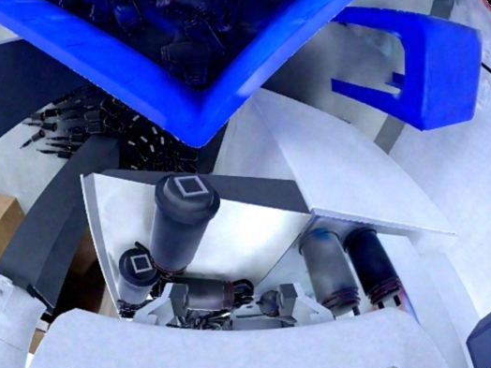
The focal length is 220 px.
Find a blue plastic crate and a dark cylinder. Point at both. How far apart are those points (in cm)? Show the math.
Blue plastic crate: at (243, 78), depth: about 25.2 cm
Dark cylinder: at (198, 204), depth: about 13.3 cm
Offset in the image plane: about 15.2 cm
Depth offset = 25.2 - 13.3 = 11.9 cm
Straight-line distance = sqrt(offset in the image plane^2 + depth offset^2) = sqrt(15.2^2 + 11.9^2) = 19.3 cm
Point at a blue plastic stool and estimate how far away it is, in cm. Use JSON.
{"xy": [450, 95], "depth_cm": 31.4}
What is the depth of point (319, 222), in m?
0.207
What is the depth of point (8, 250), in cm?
33.2
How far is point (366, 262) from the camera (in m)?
0.184
